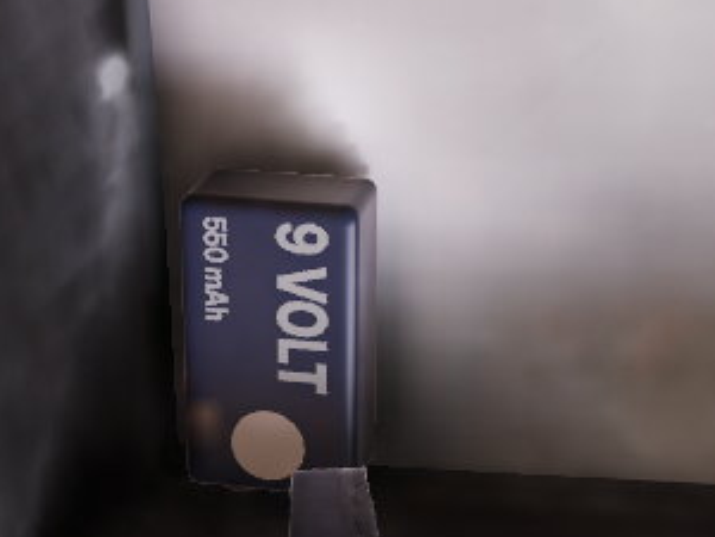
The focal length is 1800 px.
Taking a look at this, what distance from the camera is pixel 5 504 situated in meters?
0.246

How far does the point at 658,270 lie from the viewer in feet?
0.854

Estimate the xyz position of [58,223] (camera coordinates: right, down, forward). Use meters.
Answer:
(-0.042, -0.006, 0.252)

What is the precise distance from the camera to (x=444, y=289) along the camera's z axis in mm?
268

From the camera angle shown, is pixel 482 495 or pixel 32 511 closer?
pixel 32 511

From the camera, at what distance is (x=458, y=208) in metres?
0.263

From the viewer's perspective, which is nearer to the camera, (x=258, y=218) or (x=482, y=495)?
(x=258, y=218)

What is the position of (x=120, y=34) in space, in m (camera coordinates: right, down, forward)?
(-0.034, -0.034, 0.261)

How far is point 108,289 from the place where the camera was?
0.266m

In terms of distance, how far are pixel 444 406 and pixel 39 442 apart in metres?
0.062

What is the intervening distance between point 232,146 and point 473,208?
0.037 m

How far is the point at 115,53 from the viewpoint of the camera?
260mm

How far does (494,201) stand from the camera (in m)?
0.262

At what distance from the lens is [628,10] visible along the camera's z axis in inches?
9.80

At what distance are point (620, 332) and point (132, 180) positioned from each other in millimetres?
76

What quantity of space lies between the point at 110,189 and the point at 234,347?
30 millimetres
